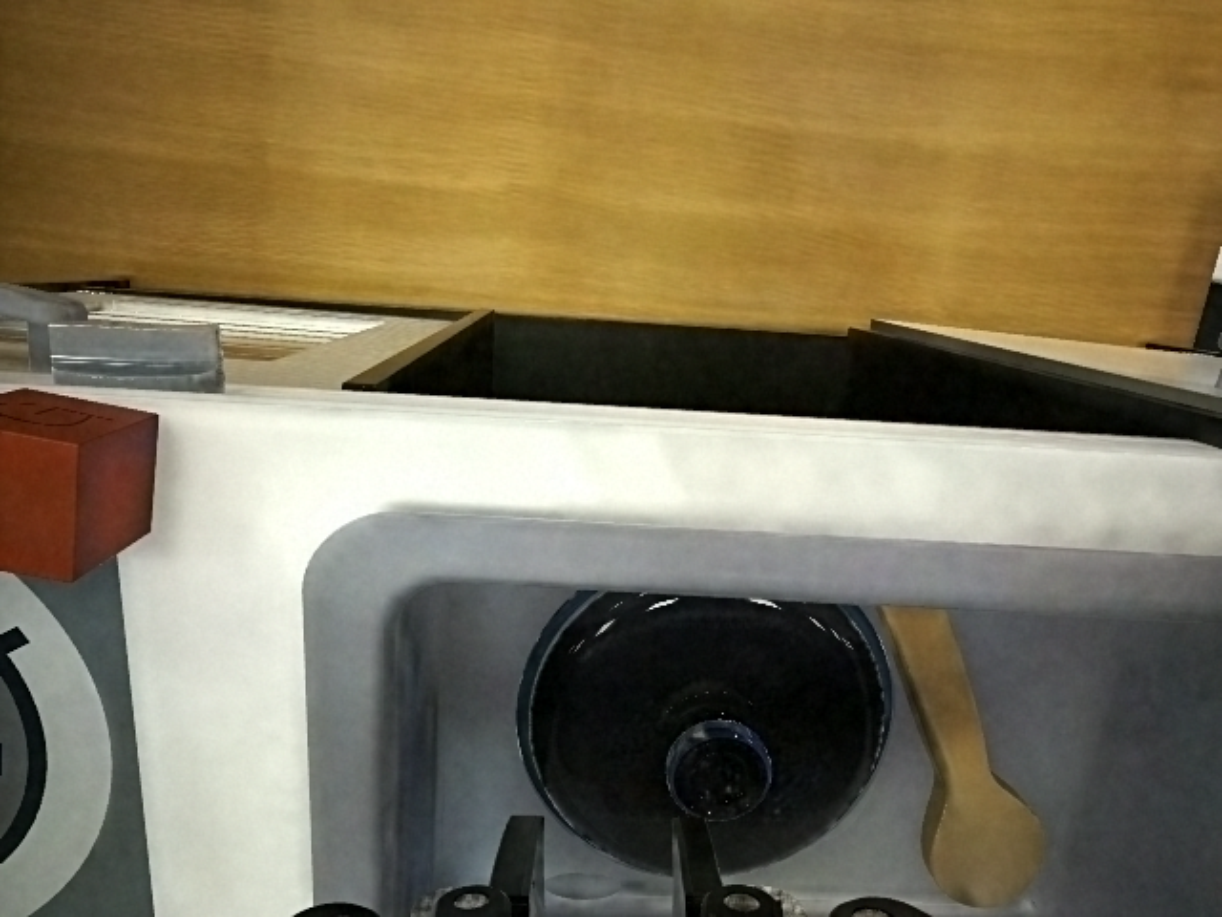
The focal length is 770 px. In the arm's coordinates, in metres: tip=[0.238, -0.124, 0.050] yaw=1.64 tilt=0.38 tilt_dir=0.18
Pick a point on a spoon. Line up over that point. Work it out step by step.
Spoon: pixel (978, 830)
Where the gripper would land: (597, 664)
Gap right in the image ≈ 0.129 m
Gap up in the image ≈ -0.069 m
Image right, in the arm's axes = (cos(yaw), sin(yaw)) = (cos(1.64), sin(1.64)) = (-0.069, 0.998)
Image up, in the arm's axes = (-sin(yaw), cos(yaw)) = (-0.998, -0.069)
Move = gap right * image right + gap up * image up = 0.129 * (-0.069, 0.998) + (-0.069) * (-0.998, -0.069) = (0.060, 0.134) m
Target = tip + move = (0.238, -0.124) + (0.060, 0.134) = (0.298, 0.010) m
Distance to move = sqrt(0.060^2 + 0.134^2) = 0.147 m
Lined up before moving (within 0.02 m)? 0.147 >= 0.02, so no
